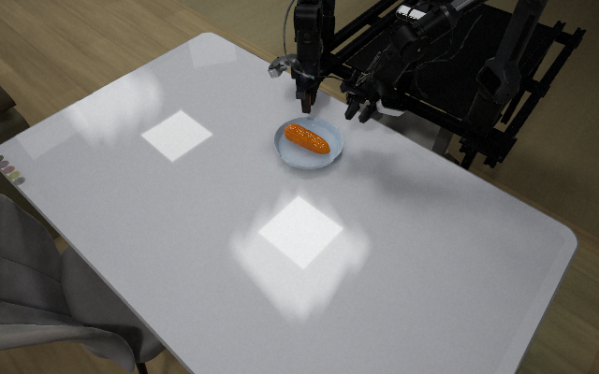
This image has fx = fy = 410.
<question>How far is the orange corn at [305, 141] from me, looking through this camera (centimeters)?</question>
<answer>104.0</answer>
<question>What's the range from the camera to the surface at [92, 339] (centimeters)?</question>
<answer>80.7</answer>
<question>How much distance separates the camera from the surface at [538, 37] (centimeters)?</question>
<answer>151.3</answer>
